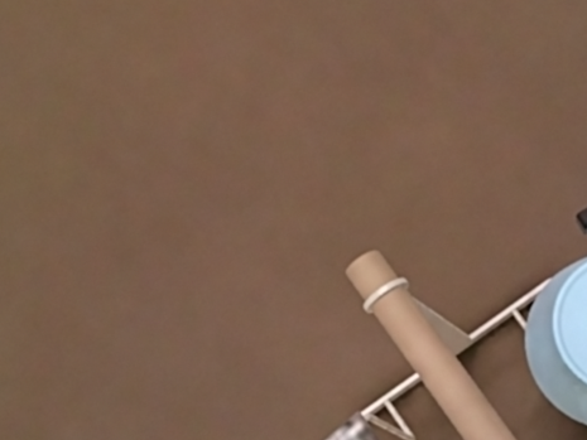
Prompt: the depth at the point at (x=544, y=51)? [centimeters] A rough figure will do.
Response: Roughly 74 cm.

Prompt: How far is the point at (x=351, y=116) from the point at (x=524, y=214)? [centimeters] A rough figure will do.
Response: Roughly 10 cm.

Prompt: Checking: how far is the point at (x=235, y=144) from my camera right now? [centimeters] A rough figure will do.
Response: Roughly 77 cm.

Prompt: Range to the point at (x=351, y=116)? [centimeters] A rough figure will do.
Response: Roughly 76 cm.

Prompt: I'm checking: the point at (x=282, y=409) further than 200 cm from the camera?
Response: No.

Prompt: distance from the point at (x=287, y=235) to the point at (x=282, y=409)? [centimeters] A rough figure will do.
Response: Roughly 9 cm.

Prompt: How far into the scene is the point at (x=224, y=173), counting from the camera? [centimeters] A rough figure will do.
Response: Roughly 77 cm.

